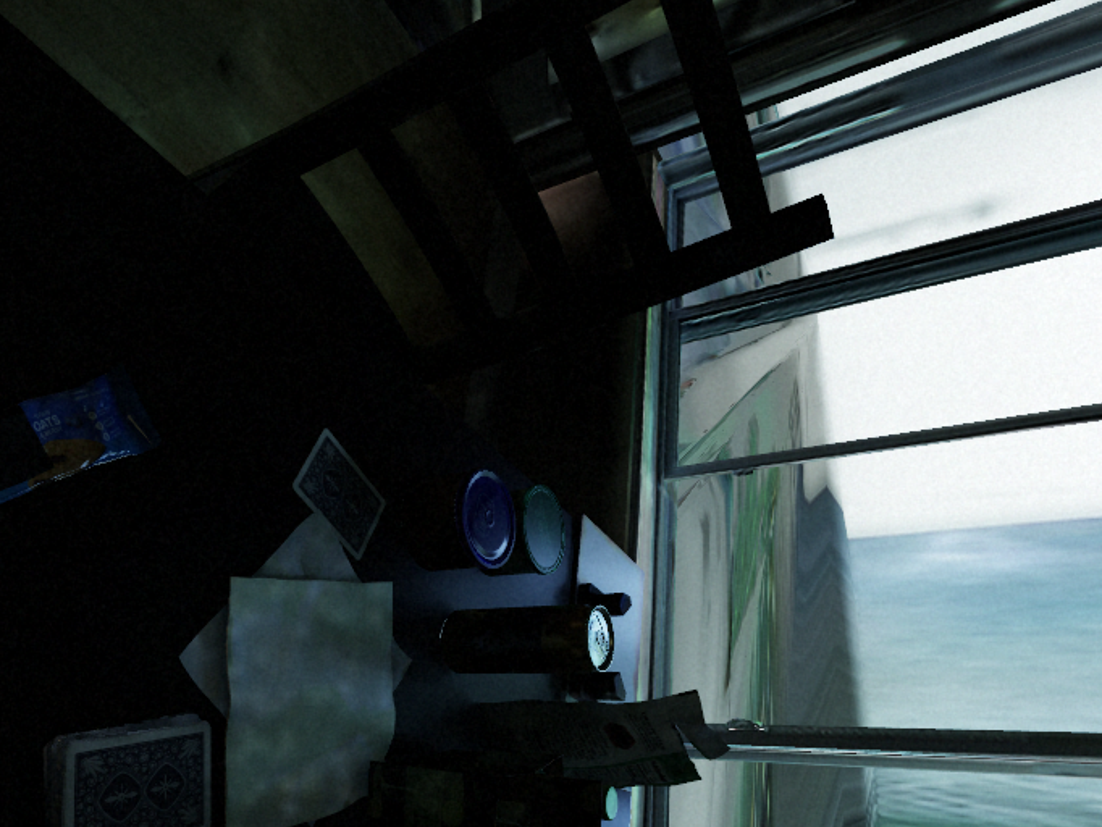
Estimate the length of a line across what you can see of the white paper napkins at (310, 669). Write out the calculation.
Real size ≈ 16.5 cm
Endpoints: (307, 821), (313, 579)
Size in pixels = √((313 − 307)² + (821 − 579)²) = 242 px
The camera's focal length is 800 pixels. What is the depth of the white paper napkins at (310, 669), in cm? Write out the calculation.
Distance = focal length × real size ÷ size in pixels = 800 × 16.5 ÷ 242 = 54.5 cm
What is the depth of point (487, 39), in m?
0.872
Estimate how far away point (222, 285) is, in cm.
53.7
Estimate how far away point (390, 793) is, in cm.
59.3
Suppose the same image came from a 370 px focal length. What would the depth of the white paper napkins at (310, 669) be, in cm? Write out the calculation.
Distance = focal length × real size ÷ size in pixels = 370 × 16.5 ÷ 242 = 25.2 cm
